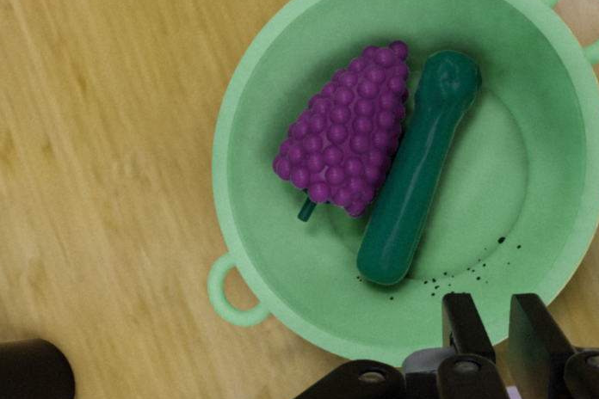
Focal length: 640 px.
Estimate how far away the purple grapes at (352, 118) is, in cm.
27.6
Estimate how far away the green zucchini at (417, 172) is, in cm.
26.6
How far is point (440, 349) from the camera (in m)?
0.140
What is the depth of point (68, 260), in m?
0.372
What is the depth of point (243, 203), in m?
0.280
